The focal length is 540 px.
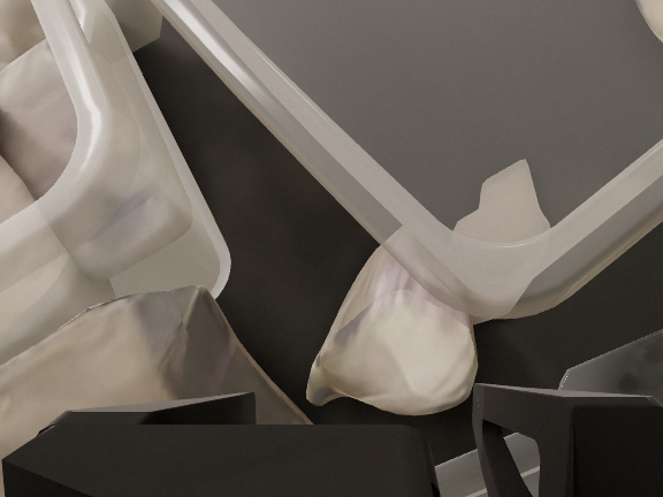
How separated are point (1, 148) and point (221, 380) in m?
0.167

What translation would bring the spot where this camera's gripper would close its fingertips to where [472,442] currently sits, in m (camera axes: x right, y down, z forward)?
(0.052, 0.034, 0.060)

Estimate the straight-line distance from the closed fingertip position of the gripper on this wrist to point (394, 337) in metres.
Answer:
0.040

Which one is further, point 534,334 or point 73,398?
point 534,334

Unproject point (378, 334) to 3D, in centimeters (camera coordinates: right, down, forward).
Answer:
(1.8, 3.4, 21.0)

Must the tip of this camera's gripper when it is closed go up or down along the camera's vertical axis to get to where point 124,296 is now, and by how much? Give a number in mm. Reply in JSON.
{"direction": "up", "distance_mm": 32}

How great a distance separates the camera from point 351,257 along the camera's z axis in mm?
276

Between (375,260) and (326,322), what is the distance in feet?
0.138

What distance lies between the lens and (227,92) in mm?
329

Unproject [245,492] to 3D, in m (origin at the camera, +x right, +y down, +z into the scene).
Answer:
(-0.013, 0.036, 0.081)

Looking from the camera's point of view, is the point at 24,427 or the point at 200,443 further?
the point at 24,427

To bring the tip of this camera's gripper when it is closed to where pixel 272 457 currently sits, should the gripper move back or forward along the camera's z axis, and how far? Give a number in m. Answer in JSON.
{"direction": "back", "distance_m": 0.083}

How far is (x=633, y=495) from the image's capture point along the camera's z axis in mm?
95

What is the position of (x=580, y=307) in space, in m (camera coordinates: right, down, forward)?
(0.113, 0.027, 0.238)

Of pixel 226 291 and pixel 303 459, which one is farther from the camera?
pixel 226 291

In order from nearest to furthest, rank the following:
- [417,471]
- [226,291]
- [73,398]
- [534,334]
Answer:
[417,471] < [73,398] < [534,334] < [226,291]

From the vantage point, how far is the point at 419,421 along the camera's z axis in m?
0.243

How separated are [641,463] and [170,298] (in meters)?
0.185

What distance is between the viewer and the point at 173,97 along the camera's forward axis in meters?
0.339

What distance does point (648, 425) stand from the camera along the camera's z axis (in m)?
0.093

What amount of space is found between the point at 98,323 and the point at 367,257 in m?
0.125

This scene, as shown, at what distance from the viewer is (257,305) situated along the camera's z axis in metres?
0.282

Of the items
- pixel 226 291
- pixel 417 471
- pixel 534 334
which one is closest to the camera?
pixel 417 471

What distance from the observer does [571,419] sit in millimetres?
94

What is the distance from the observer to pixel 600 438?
9.4 centimetres

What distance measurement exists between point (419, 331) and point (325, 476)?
128 millimetres

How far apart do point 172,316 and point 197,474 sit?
14.4cm
